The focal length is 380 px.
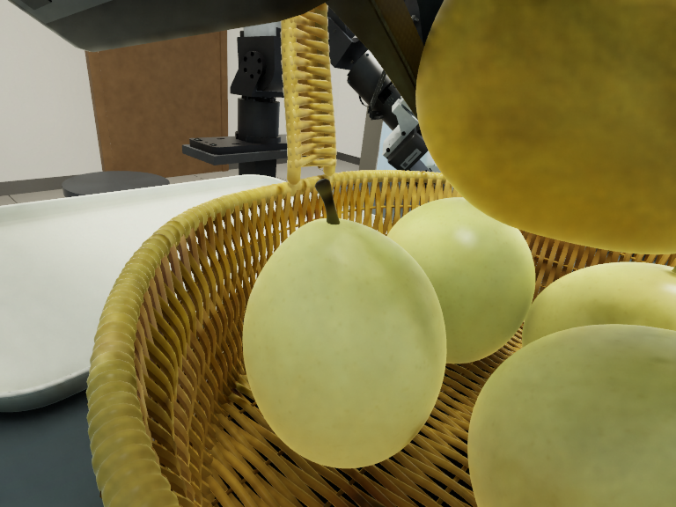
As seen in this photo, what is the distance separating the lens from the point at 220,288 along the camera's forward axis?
15.1 cm

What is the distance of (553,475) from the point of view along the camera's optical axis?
7.8 centimetres

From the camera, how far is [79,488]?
0.13 meters

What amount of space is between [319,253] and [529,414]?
6.4 centimetres

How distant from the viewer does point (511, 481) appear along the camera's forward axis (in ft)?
0.28

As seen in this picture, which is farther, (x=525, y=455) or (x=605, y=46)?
(x=525, y=455)

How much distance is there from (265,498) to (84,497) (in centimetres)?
5.9

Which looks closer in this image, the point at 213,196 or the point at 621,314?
the point at 621,314

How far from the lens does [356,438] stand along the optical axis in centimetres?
10.7

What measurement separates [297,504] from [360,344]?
0.07 m

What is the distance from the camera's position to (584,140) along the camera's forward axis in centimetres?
6.8

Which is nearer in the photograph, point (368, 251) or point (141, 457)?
point (141, 457)

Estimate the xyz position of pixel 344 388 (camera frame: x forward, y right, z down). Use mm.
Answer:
(100, 2, 35)

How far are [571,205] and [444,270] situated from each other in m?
0.09

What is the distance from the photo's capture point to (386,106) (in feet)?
1.52

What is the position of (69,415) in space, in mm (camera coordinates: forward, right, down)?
(151, -106, 64)

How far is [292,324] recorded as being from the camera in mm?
103

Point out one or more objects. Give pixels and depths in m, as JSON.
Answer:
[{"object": "pale pear", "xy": [308, 367], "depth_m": 0.101}]
